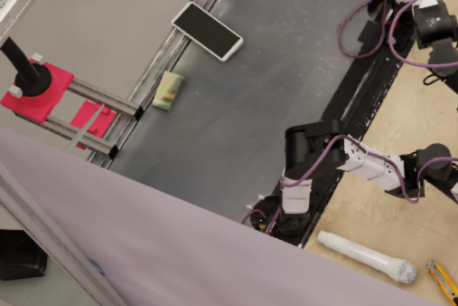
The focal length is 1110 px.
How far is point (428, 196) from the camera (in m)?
2.529
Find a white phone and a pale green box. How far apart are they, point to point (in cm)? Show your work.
White phone: pixel (188, 25), depth ≈ 280.2 cm
Pale green box: pixel (166, 94), depth ≈ 270.2 cm
Difference in the image plane ≈ 17.6 cm
Depth difference = 280.2 - 270.2 = 10.0 cm
Total distance = sqrt(difference in the image plane^2 + depth difference^2) = sqrt(17.6^2 + 10.0^2) = 20.2 cm
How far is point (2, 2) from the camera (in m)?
1.693
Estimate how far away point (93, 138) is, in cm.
265.5
